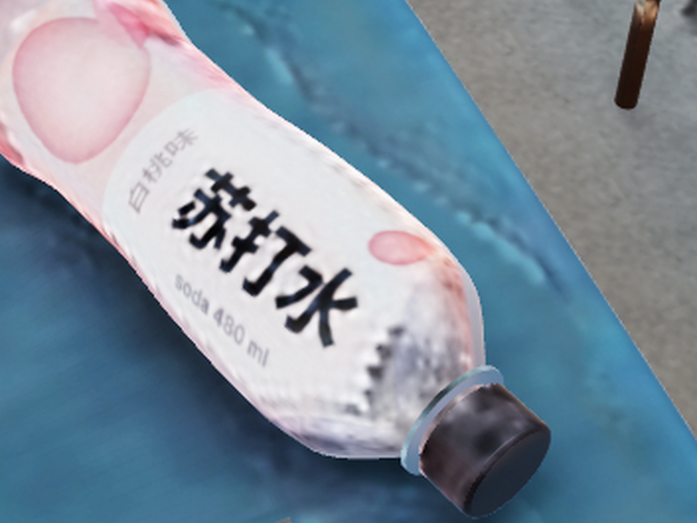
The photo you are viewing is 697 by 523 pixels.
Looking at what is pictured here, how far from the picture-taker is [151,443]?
1.512 ft

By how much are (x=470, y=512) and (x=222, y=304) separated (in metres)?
0.079

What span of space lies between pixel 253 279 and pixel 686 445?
0.415 ft

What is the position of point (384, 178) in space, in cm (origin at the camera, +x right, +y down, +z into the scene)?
(1.1, -2.5, 52.0)

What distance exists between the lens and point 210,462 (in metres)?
0.457

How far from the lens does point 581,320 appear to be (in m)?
0.487

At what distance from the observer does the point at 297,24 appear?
0.561 meters

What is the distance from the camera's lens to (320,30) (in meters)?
0.559

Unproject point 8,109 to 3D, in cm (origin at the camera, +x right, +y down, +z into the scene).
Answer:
(-9.2, -4.1, 47.6)

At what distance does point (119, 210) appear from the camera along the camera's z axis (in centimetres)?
45.6

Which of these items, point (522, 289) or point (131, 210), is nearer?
point (131, 210)

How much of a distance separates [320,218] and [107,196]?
6.5cm

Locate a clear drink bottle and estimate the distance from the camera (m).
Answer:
(87, 54), 0.468 m

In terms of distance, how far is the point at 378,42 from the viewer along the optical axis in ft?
1.825

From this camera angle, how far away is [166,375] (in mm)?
474

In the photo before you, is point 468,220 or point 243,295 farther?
point 468,220

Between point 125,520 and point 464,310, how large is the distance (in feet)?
0.335

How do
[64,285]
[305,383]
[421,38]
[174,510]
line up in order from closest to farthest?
[305,383]
[174,510]
[64,285]
[421,38]
